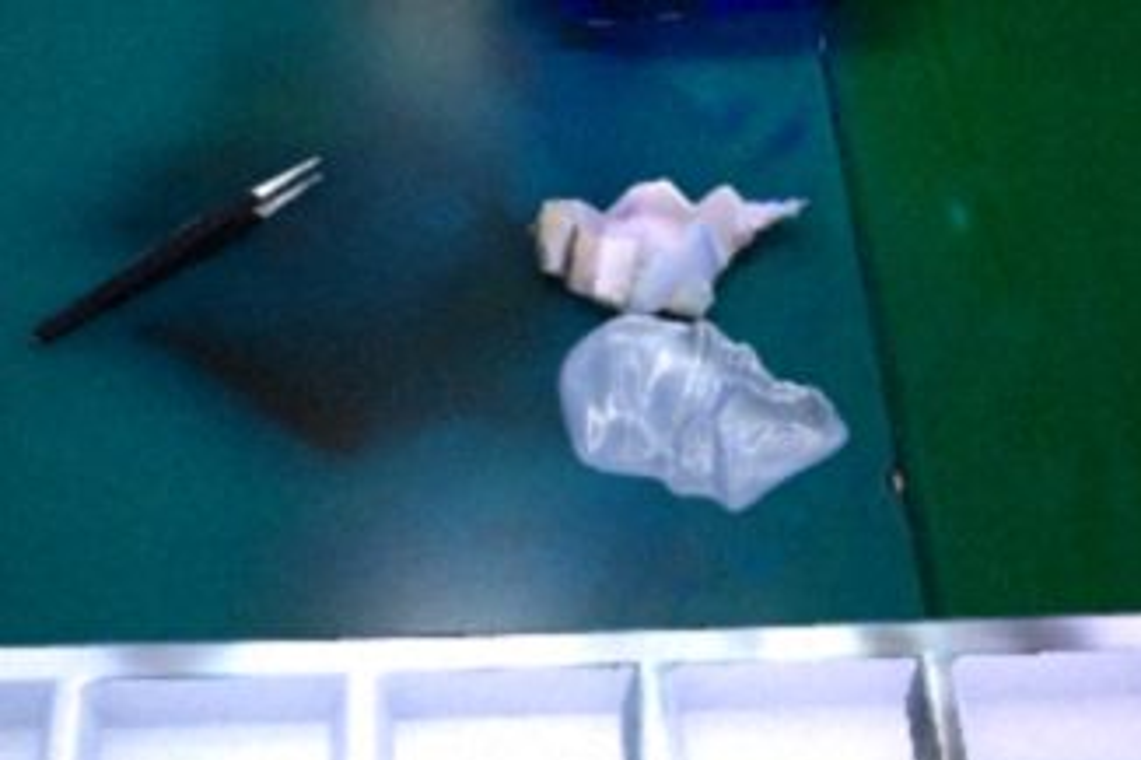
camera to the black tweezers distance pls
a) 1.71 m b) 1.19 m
b) 1.19 m
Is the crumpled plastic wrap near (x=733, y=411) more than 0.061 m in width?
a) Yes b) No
a) Yes
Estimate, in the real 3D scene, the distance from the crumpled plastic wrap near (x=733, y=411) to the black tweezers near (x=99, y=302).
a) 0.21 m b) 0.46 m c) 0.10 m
a) 0.21 m
